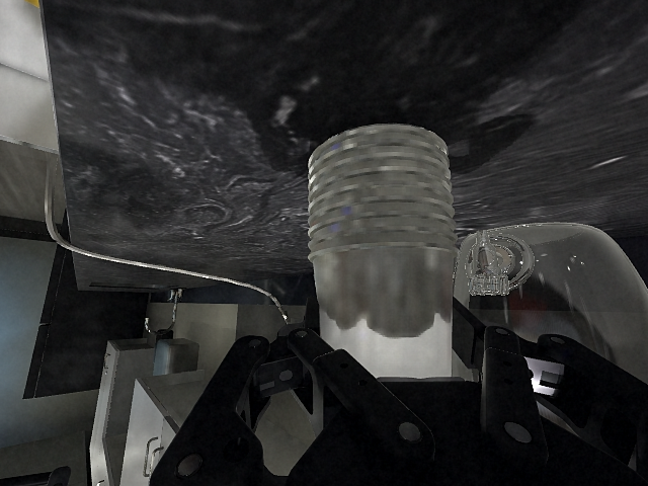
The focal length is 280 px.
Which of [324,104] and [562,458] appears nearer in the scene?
[562,458]

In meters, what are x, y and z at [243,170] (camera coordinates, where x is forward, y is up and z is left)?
(0.207, 0.054, 0.060)

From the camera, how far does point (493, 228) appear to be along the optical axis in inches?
13.80

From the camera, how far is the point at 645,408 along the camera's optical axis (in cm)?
7.7

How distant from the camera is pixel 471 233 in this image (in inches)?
14.81

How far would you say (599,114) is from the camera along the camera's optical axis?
14.2 centimetres

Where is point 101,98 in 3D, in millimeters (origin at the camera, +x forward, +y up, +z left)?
(136, 70, 108)

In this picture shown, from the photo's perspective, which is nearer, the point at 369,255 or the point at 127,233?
the point at 369,255

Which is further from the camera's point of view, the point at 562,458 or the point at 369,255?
the point at 369,255

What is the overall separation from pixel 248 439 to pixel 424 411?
1.90 inches

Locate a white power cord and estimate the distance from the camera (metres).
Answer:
[52,165], 0.396 metres

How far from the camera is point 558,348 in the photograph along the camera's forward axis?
0.104m

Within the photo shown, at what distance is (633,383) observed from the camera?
0.086 meters

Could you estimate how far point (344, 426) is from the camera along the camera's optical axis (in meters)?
0.074

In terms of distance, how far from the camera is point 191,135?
16.4 cm

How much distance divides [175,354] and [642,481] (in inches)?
72.45

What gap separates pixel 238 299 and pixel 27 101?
42.35 inches

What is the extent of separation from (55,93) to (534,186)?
315mm
